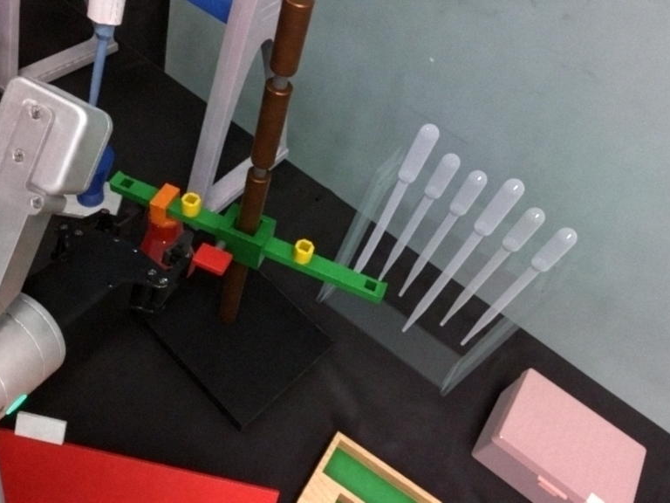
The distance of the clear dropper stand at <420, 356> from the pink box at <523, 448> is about 12.1 centimetres.
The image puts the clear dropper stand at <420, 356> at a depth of 53.6 centimetres.
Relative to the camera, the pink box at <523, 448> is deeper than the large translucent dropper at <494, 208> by 7.0 centimetres.
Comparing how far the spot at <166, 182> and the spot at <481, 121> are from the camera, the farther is the spot at <481, 121>.
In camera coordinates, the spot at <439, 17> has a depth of 76.9 centimetres.
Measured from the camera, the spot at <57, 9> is 73.0 centimetres away.
